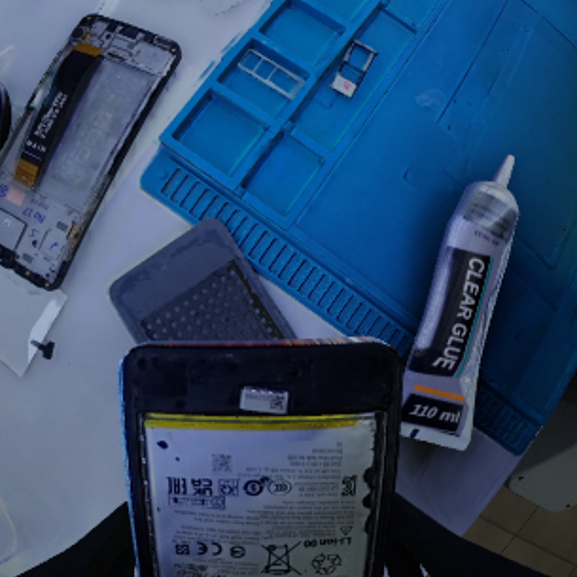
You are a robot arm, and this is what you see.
Given the open phone at <227, 453> and the blue silicone repair mat at <256, 157>, return the one closer to the camera.
It's the open phone.
Let me check the distance from the open phone at <227, 453> to the blue silicone repair mat at <256, 157>. Use inches. A rough figure will do.
Around 6 in.
What's the distance from my viewpoint to the glue tube at <441, 388> (inches)? A rough figure will do.
The glue tube at <441, 388> sits about 9 in away.
Can you tell me whether the spot at <31, 524> or the spot at <207, 549> is closer to the camera?
Looks like the spot at <207, 549>.
I'm trying to figure out how much farther back the spot at <364, 150> is than the spot at <275, 564>. Any idea (inches)? A rough figure will do.
I'd say 5 in.
